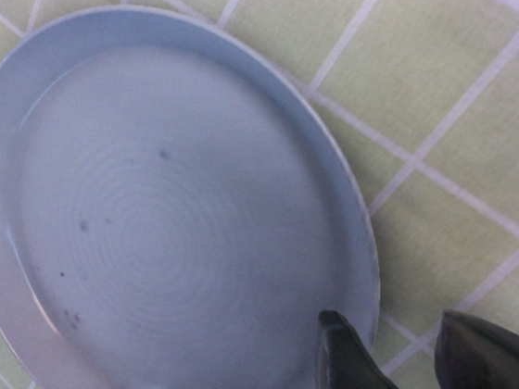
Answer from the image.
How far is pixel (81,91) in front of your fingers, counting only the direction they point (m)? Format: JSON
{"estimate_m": 0.076}
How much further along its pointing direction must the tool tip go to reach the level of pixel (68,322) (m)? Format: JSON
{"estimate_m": 0.088}
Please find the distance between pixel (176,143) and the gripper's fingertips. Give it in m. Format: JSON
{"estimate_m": 0.097}
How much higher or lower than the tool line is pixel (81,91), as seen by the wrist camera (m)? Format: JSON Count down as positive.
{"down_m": -0.067}
